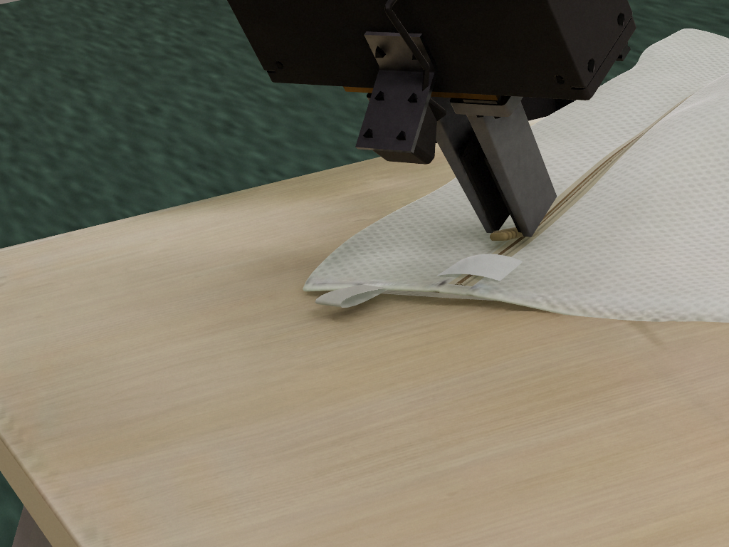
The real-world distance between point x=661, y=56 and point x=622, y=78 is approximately 1.7 inches.
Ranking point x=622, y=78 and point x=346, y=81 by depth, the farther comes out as point x=622, y=78.
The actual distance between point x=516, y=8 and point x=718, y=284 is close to 5.6 inches.
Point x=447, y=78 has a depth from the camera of 37.1 inches.
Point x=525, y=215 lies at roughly 39.4 inches from the camera.
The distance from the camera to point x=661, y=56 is 48.2 inches.
